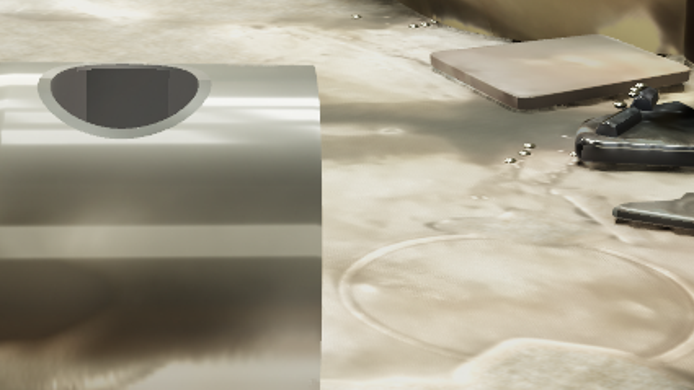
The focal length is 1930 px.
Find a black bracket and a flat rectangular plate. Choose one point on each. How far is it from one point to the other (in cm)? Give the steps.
Black bracket: pixel (640, 121), depth ≈ 80.3 cm
Flat rectangular plate: pixel (573, 70), depth ≈ 88.6 cm
Difference across the image ≈ 3.0 cm
Depth difference = 88.6 - 80.3 = 8.3 cm
Total distance = √(difference across the image² + depth difference²) = √(3.0² + 8.3²) = 8.8 cm
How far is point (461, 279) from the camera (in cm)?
65.5
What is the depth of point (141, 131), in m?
0.462
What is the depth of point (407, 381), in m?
0.576
